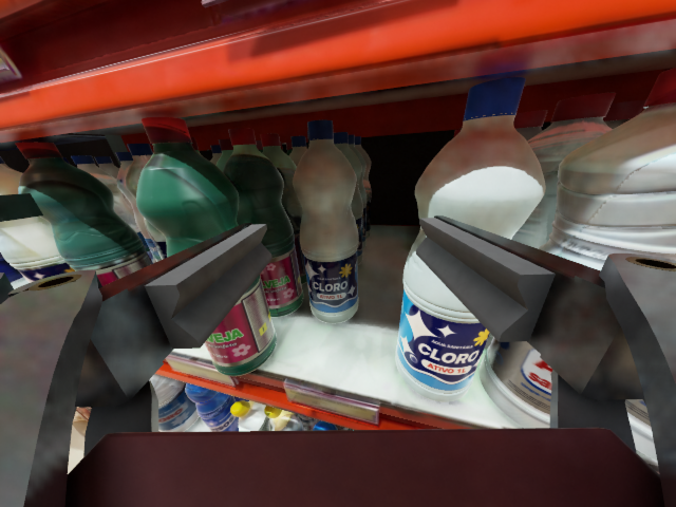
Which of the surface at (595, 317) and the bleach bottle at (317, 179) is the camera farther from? I'd go with the bleach bottle at (317, 179).
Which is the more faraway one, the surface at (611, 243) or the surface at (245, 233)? Farther: the surface at (611, 243)
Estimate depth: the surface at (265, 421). Roughly 454mm.
